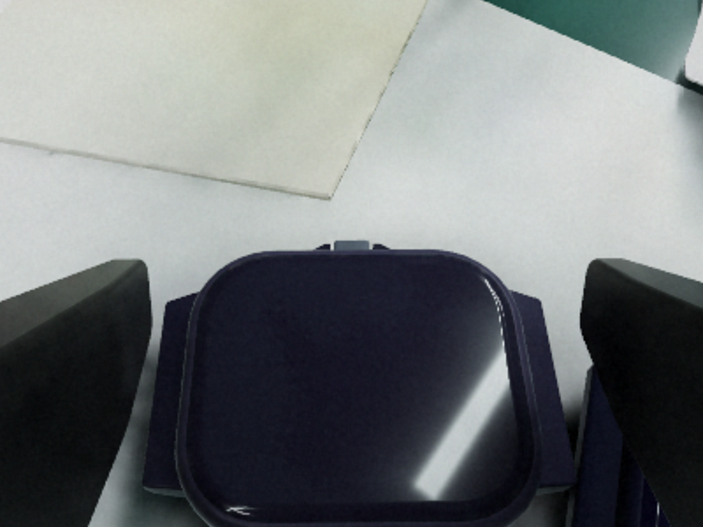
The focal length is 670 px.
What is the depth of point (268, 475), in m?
0.090
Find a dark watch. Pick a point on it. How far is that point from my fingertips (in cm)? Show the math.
Where the fingertips would meet: at (366, 299), depth ≈ 9.0 cm
Dark watch: at (336, 404), depth ≈ 9.5 cm
Ahead = object depth - fingertip depth = 9.5 - 9.0 = 0.5 cm
Right of the fingertips ≈ -0.4 cm
Down from the fingertips ≈ 1.6 cm
Total distance = √(ahead² + right² + down²) = √(0.5² + (-0.4)² + 1.6²) = 1.7 cm
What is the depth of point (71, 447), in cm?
6.5
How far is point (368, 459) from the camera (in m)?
0.091
